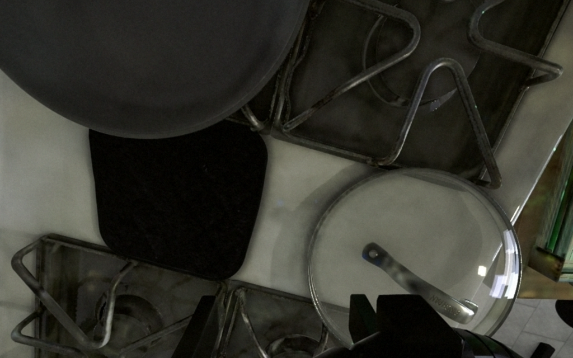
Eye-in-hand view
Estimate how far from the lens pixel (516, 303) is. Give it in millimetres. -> 1294 millimeters
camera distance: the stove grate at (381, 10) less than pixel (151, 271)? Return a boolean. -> True
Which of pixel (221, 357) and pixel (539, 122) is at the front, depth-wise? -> Pixel (539, 122)
